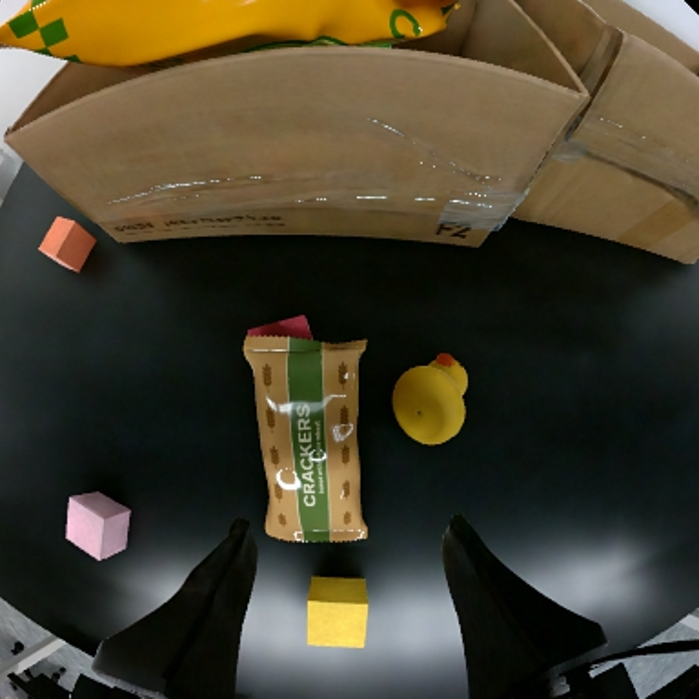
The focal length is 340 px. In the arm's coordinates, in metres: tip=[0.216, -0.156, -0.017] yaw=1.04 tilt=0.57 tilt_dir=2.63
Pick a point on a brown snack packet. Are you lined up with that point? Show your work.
Brown snack packet: pixel (306, 472)
Where the gripper would land: (349, 498)
Offset right in the picture ≈ -0.023 m
Offset up in the picture ≈ 0.017 m
Picture right, in the arm's axes = (cos(yaw), sin(yaw)) = (cos(1.04), sin(1.04)) = (0.506, 0.862)
Picture up, in the arm's axes = (-sin(yaw), cos(yaw)) = (-0.862, 0.506)
Move = offset right * picture right + offset up * picture up = -0.023 * (0.506, 0.862) + 0.017 * (-0.862, 0.506) = (-0.026, -0.011) m
Goal = tip + move = (0.216, -0.156) + (-0.026, -0.011) = (0.190, -0.167) m
Distance to move = sqrt((-0.026)^2 + (-0.011)^2) = 0.028 m
Lined up (within 0.02 m)? 0.028 >= 0.02, so no
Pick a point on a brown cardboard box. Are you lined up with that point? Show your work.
Brown cardboard box: pixel (481, 102)
Where the gripper would land: (349, 498)
Offset right in the picture ≈ 0.054 m
Offset up in the picture ≈ 0.164 m
Picture right, in the arm's axes = (cos(yaw), sin(yaw)) = (cos(1.04), sin(1.04)) = (0.506, 0.862)
Picture up, in the arm's axes = (-sin(yaw), cos(yaw)) = (-0.862, 0.506)
Move = offset right * picture right + offset up * picture up = 0.054 * (0.506, 0.862) + 0.164 * (-0.862, 0.506) = (-0.114, 0.130) m
Goal = tip + move = (0.216, -0.156) + (-0.114, 0.130) = (0.102, -0.026) m
Distance to move = sqrt((-0.114)^2 + 0.130^2) = 0.173 m
Lined up (within 0.02 m)? 0.173 >= 0.02, so no
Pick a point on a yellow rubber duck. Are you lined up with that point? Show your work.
Yellow rubber duck: pixel (419, 414)
Where the gripper would land: (349, 498)
Offset right in the picture ≈ 0.039 m
Offset up in the picture ≈ 0.047 m
Picture right, in the arm's axes = (cos(yaw), sin(yaw)) = (cos(1.04), sin(1.04)) = (0.506, 0.862)
Picture up, in the arm's axes = (-sin(yaw), cos(yaw)) = (-0.862, 0.506)
Move = offset right * picture right + offset up * picture up = 0.039 * (0.506, 0.862) + 0.047 * (-0.862, 0.506) = (-0.021, 0.057) m
Goal = tip + move = (0.216, -0.156) + (-0.021, 0.057) = (0.195, -0.099) m
Distance to move = sqrt((-0.021)^2 + 0.057^2) = 0.061 m
Lined up (within 0.02 m)? 0.061 >= 0.02, so no
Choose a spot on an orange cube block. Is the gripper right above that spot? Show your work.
Orange cube block: pixel (64, 243)
Where the gripper would land: (349, 498)
Offset right in the picture ≈ -0.239 m
Offset up in the picture ≈ 0.176 m
Picture right, in the arm's axes = (cos(yaw), sin(yaw)) = (cos(1.04), sin(1.04)) = (0.506, 0.862)
Picture up, in the arm's axes = (-sin(yaw), cos(yaw)) = (-0.862, 0.506)
Move = offset right * picture right + offset up * picture up = -0.239 * (0.506, 0.862) + 0.176 * (-0.862, 0.506) = (-0.273, -0.117) m
Goal = tip + move = (0.216, -0.156) + (-0.273, -0.117) = (-0.057, -0.273) m
Distance to move = sqrt((-0.273)^2 + (-0.117)^2) = 0.297 m
Lined up (within 0.02 m)? 0.297 >= 0.02, so no
